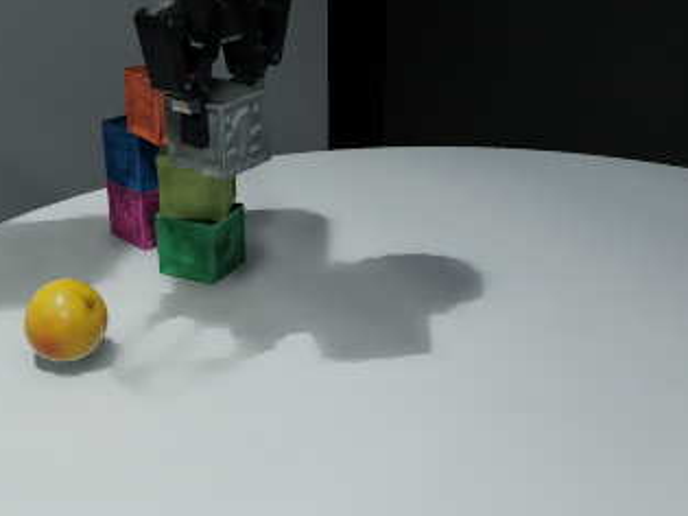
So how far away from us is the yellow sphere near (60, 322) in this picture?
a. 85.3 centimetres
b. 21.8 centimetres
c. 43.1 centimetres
a. 85.3 centimetres
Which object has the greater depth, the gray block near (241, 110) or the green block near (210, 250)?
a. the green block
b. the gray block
a. the green block
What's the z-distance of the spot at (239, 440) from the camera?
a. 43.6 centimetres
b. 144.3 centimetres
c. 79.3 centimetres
c. 79.3 centimetres
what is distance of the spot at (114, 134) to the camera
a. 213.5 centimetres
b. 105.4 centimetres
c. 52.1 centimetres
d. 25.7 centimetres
b. 105.4 centimetres
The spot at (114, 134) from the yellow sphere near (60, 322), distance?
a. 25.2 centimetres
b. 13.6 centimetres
a. 25.2 centimetres
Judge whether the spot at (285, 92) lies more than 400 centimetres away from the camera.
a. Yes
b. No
b. No
